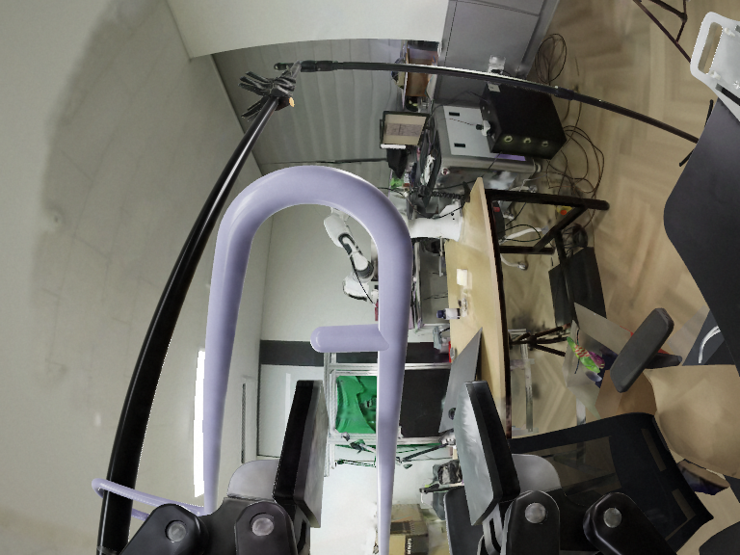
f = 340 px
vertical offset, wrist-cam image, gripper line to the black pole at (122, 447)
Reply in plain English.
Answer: It's 10.3 centimetres down.
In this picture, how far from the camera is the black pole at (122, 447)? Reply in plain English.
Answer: The depth is 16.9 centimetres.
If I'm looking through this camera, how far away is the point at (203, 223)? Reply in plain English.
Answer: 32.3 centimetres.
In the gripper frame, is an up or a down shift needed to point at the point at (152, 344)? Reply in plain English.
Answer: Move the gripper down.
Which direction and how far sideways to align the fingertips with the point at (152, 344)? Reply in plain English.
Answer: It's 17.5 centimetres left.
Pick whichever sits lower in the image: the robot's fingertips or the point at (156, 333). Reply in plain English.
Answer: In the image, the robot's fingertips appear lower than the point at (156, 333).
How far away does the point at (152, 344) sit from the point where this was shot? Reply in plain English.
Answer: It's roughly 22.6 centimetres from the lens.
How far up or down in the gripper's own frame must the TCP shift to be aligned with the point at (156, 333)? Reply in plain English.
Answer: It's 7.4 centimetres down.
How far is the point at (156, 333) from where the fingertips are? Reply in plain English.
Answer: The gap is 22.1 centimetres.
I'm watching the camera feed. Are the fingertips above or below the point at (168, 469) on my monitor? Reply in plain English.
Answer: In the picture, the fingertips are above the point at (168, 469).
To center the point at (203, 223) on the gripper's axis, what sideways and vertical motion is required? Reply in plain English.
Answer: Go 17.8 centimetres left and 3.1 centimetres down.
